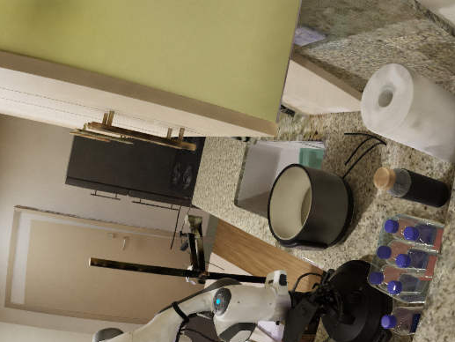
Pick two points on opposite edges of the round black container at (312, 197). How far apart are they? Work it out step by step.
Physical size ≈ 25.6 cm
Edges: (300, 249), (320, 169)
Size in the image = sqrt((320 - 300)^2 + (249 - 169)^2) = 82 px
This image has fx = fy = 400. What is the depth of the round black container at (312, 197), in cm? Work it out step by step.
Distance from the camera = focal length * physical size / size in the image = 400 * 25.6 / 82 = 124.9 cm
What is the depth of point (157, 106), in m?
0.498
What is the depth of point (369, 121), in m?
0.822
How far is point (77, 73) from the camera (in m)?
0.436
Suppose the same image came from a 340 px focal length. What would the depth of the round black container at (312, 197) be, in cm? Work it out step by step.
Distance from the camera = focal length * physical size / size in the image = 340 * 25.6 / 82 = 106.1 cm
